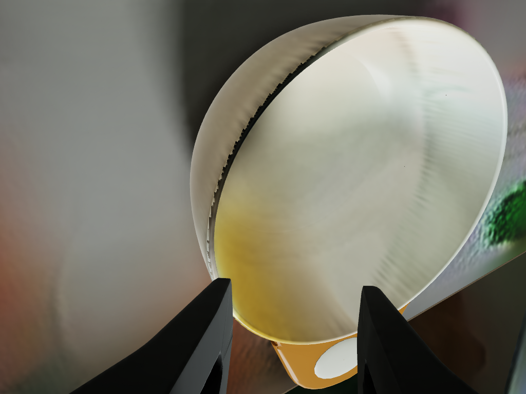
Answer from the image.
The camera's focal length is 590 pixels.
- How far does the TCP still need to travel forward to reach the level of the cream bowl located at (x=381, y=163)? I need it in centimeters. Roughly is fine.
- 11 centimeters.
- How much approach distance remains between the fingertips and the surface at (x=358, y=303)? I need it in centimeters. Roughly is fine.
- Roughly 7 centimeters ahead of the tips.
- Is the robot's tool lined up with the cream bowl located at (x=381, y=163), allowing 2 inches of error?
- yes
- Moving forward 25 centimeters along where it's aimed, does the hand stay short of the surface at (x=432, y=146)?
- no
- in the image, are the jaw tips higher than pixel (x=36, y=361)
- Yes.
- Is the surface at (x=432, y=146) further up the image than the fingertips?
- Yes.
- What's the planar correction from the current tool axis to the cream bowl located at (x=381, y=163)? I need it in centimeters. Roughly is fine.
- Move the gripper 3 centimeters right and 3 centimeters down.
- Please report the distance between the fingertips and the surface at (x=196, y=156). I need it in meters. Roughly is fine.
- The gap is 0.06 meters.
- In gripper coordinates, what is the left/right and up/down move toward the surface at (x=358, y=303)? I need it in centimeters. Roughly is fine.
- In the gripper's frame, pointing the fingers straight at the surface at (x=358, y=303) calls for a shift of 2 centimeters right and 6 centimeters down.
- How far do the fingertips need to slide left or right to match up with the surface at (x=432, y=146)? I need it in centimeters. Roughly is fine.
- About 5 centimeters right, I think.
